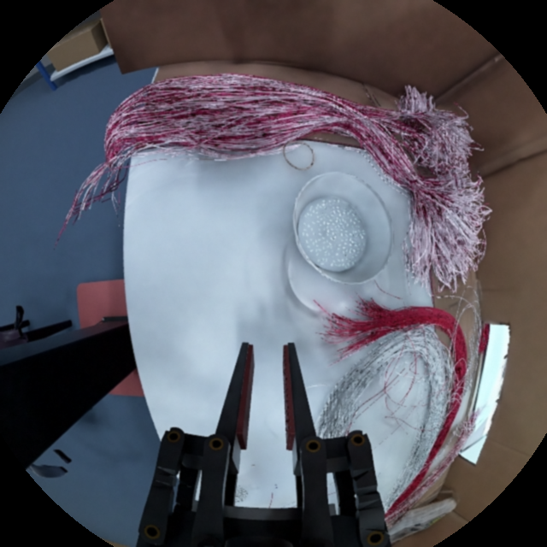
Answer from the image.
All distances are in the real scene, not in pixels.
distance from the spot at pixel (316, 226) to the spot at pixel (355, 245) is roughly 2.2 inches
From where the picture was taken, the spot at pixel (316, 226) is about 9.5 inches away.
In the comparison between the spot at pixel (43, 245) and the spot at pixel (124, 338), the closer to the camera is the spot at pixel (124, 338).
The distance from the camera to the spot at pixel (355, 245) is 9.9 inches.
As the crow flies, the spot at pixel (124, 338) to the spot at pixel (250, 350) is 23.8 inches.
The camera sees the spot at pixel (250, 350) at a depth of 5.4 inches.
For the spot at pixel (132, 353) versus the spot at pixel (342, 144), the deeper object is the spot at pixel (132, 353).
